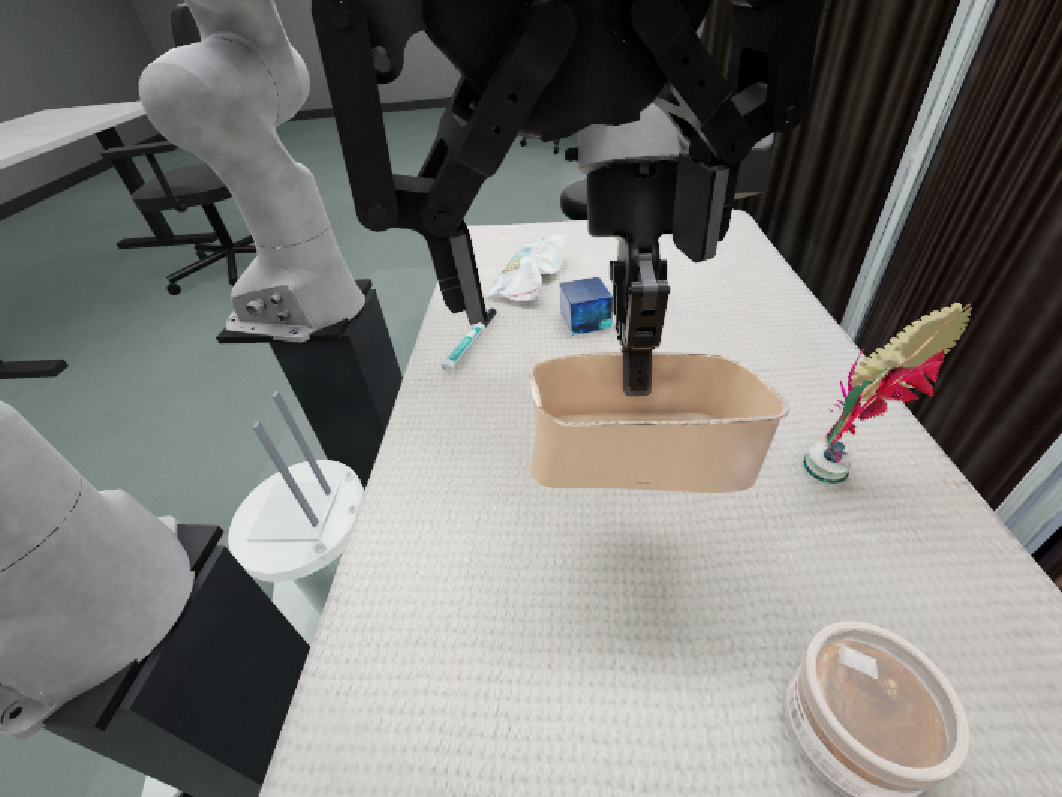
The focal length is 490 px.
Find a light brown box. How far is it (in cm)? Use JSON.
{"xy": [685, 409], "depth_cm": 40.8}
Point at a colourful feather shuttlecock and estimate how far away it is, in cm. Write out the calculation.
Pixel: (924, 342)
Endpoints: (803, 463), (964, 307)
Apparent size = √((964 − 803)² + (463 − 307)²) = 224 px
Real size ≈ 19.5 cm
Distance = focal length × real size ÷ apparent size = 490 × 19.5 ÷ 224 = 42.7 cm
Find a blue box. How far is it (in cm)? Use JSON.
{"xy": [587, 300], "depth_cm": 69.0}
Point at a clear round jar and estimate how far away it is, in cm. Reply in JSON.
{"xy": [862, 785], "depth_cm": 29.3}
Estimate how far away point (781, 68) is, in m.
0.150
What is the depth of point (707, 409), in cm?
40.2
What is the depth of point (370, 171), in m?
0.136
